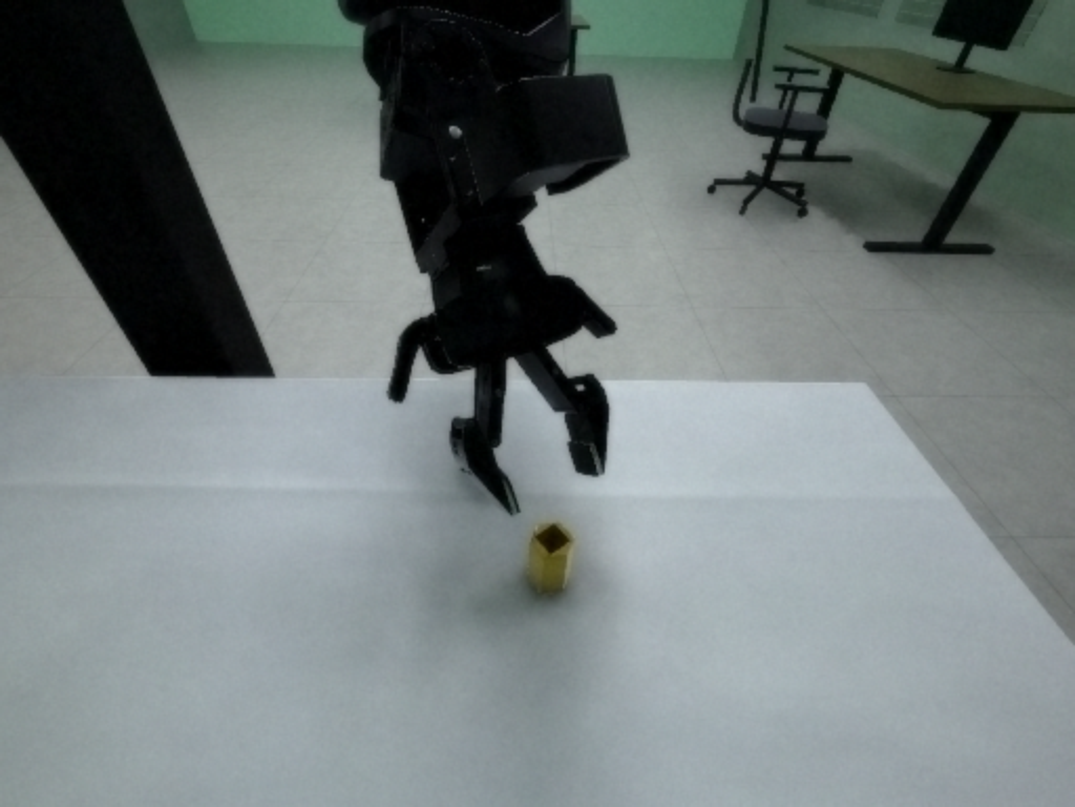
From the image, the width of the yellow sleeve is estimated at 2.8 cm.
The depth of the yellow sleeve is 32.0 cm.
The actual length of the yellow sleeve is close to 4.8 cm.
